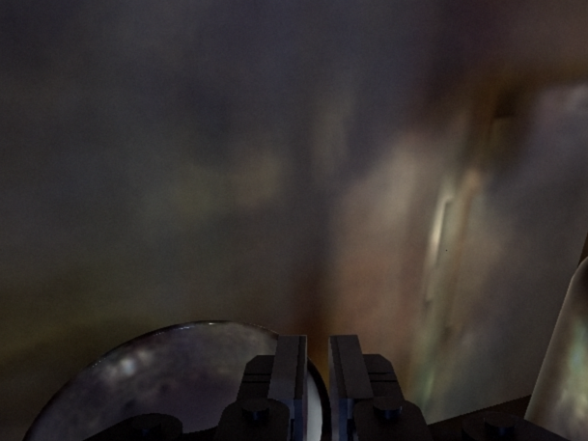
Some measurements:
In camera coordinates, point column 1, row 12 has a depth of 16.7 centimeters.
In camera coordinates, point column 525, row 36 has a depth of 22.7 centimeters.
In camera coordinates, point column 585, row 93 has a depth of 25.0 centimeters.
